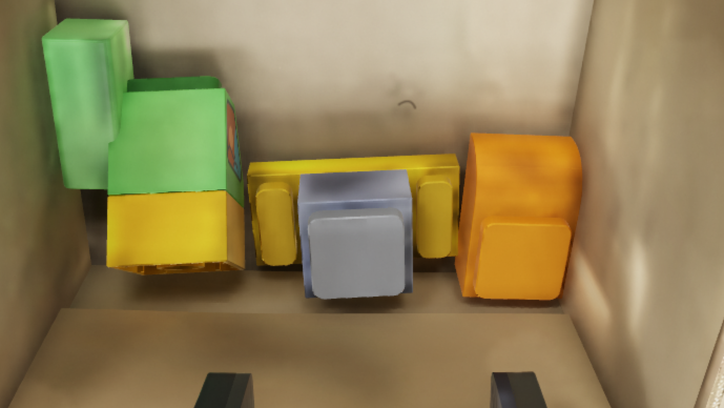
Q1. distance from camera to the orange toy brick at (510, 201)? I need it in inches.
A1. 8.8 inches from the camera.

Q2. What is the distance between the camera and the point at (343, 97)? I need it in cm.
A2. That's 22.8 centimeters.

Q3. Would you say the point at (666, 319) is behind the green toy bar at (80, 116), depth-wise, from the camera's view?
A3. No

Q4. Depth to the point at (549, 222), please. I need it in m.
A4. Roughly 0.223 meters.

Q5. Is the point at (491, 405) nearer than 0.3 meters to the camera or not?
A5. Yes

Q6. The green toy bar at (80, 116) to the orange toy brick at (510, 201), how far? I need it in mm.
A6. About 122 millimeters.

